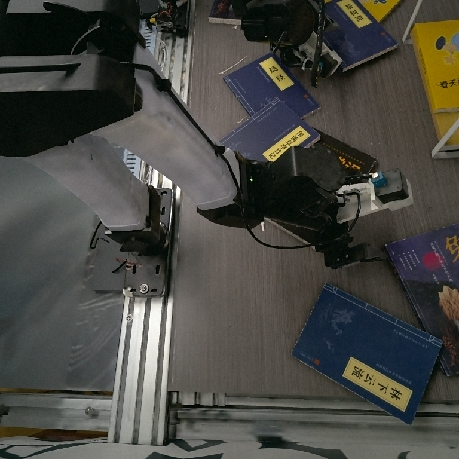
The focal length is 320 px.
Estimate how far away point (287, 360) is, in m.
0.501
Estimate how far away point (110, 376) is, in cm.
52.0
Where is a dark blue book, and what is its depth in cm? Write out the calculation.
Pixel: (397, 365)
Endpoints: (350, 390), (388, 313)
Apparent size = sqrt((388 - 350)^2 + (390 - 313)^2) = 86 px
Physical size ≈ 12.9 cm
Distance = focal length * physical size / apparent size = 320 * 12.9 / 86 = 48.0 cm
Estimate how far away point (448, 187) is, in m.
0.566
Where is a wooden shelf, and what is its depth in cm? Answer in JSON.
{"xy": [443, 125], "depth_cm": 56.6}
